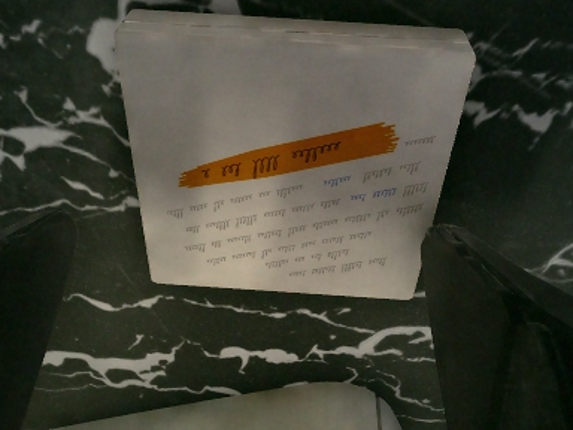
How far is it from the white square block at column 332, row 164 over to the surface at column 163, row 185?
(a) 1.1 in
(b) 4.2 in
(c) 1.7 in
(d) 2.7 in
c
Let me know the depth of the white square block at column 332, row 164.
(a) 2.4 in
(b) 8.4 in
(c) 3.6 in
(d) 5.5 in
d
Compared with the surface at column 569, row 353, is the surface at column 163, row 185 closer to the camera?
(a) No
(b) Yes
a
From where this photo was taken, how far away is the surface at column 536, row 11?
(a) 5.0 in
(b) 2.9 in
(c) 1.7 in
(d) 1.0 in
a
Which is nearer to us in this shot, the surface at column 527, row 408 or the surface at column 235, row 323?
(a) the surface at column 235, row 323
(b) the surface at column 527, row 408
b
